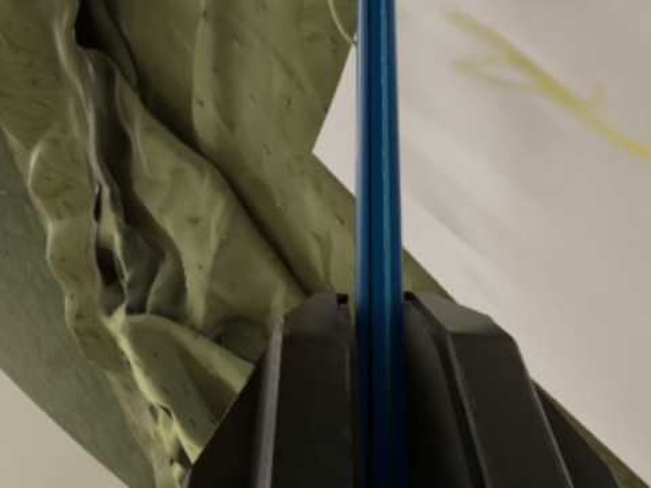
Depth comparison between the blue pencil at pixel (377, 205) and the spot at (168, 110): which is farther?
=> It's the spot at (168, 110).
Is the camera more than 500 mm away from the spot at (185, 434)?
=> Nope.
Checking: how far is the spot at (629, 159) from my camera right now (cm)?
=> Depth: 14.3 cm.
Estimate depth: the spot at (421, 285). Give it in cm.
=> Around 20.7 cm.
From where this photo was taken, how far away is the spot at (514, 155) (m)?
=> Depth: 0.161 m.
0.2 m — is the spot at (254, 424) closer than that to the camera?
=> Yep.
